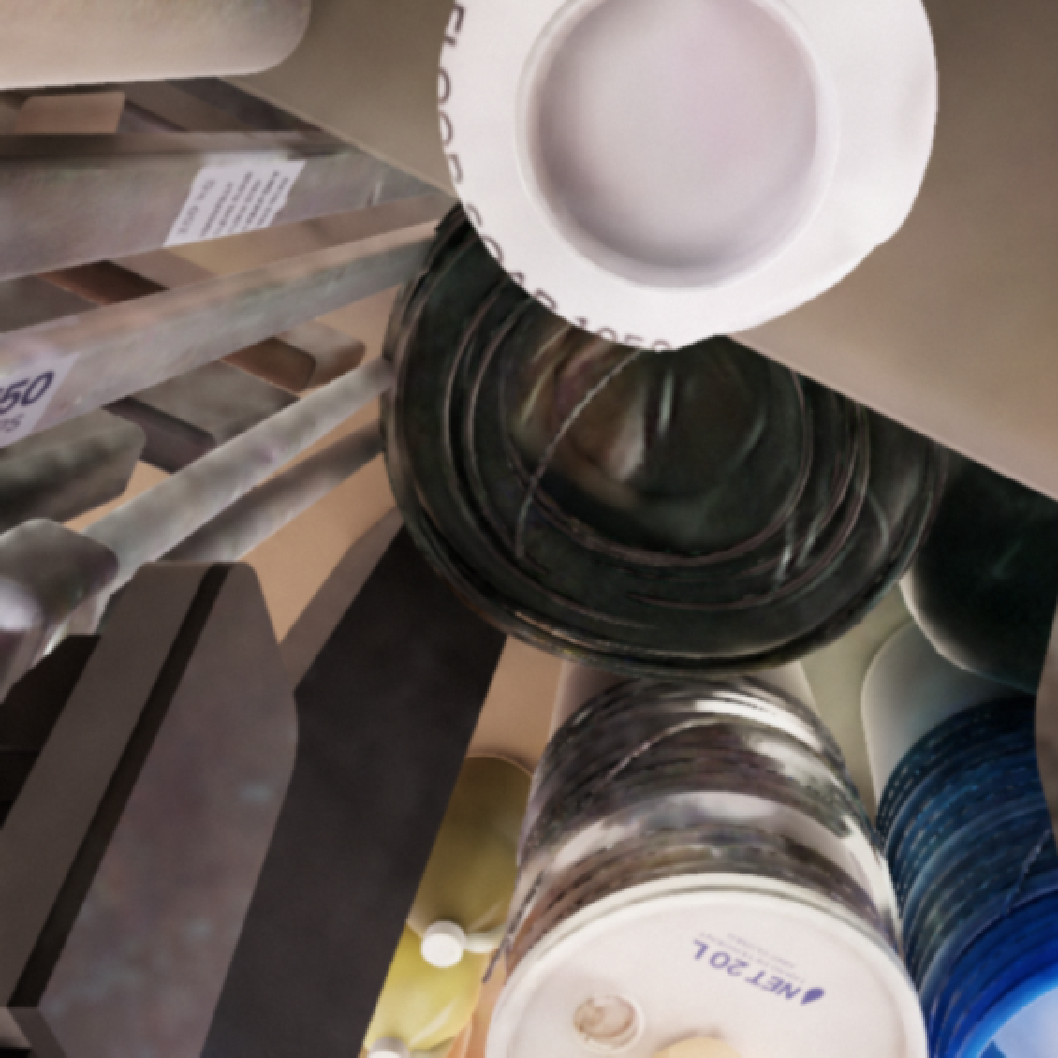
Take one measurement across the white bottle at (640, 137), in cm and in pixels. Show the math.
Actual size ≈ 4.4 cm
Endpoints: (513, 137), (838, 137)
Size in pixels = 838 - 513 = 325 px
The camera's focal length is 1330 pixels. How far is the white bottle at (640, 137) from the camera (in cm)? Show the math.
Distance = focal length · actual size / size in pixels = 1330 · 4.4 / 325 = 18.0 cm
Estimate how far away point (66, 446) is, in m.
0.538
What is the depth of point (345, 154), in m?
0.664
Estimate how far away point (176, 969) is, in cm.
8.6
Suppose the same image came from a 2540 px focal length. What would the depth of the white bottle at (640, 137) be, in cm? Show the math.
Distance = focal length · actual size / size in pixels = 2540 · 4.4 / 325 = 34.4 cm
